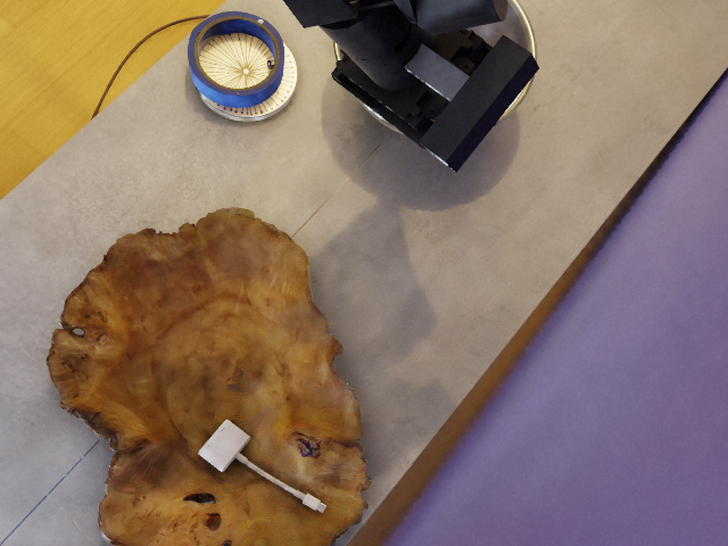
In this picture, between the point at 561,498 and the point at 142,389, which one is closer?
the point at 561,498

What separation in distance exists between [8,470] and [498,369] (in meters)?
0.494

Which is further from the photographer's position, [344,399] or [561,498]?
[344,399]

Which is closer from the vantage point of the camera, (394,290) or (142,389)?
(142,389)

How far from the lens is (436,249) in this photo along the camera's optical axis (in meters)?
0.820

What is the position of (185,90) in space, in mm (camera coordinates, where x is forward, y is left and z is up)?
(835, 177, 181)

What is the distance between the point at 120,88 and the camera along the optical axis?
5.452 feet

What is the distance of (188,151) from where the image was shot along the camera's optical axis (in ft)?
2.679

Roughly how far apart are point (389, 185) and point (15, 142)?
1039mm

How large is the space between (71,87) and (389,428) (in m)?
1.180

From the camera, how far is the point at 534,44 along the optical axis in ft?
2.666

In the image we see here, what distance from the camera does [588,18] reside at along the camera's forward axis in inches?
36.34

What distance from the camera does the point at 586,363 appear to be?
20.70 inches

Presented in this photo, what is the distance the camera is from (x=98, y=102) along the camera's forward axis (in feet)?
5.399

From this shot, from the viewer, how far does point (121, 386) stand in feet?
2.353

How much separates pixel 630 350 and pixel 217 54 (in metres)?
0.555

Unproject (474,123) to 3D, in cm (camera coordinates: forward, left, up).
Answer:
(55.4, -7.3, 9.9)
